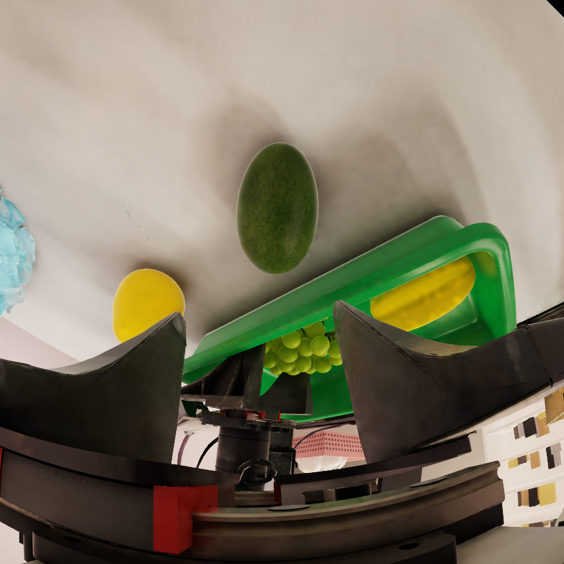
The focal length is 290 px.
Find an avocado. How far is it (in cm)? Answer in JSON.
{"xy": [268, 193], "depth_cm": 15.6}
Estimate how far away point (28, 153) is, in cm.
17.6
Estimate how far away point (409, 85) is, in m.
0.12
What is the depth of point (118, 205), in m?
0.23
